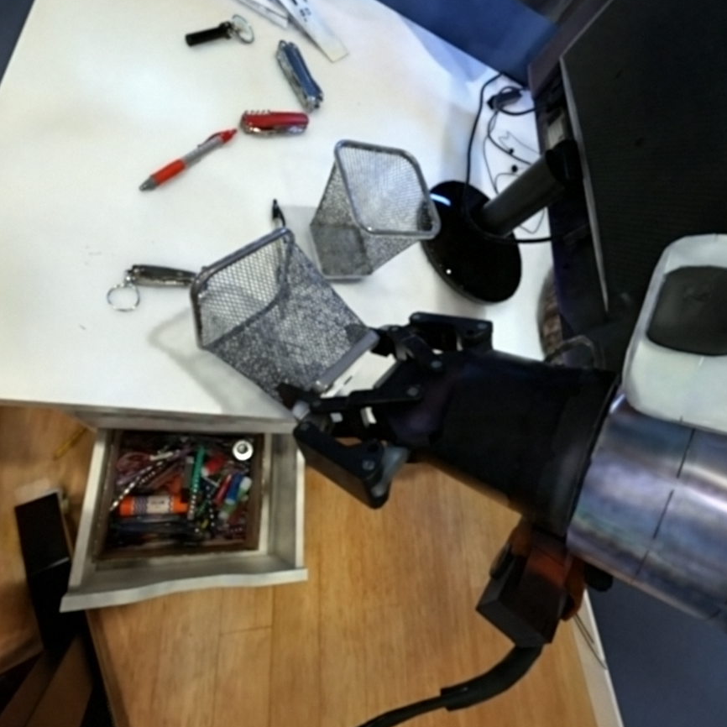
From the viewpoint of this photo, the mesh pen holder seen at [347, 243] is 0.431 m away.
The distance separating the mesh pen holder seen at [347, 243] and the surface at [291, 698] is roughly 1.113 m.
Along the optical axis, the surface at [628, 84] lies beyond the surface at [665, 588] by 0.249 m.
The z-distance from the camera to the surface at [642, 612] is 1.266 m.
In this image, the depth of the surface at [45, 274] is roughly 0.258 m.
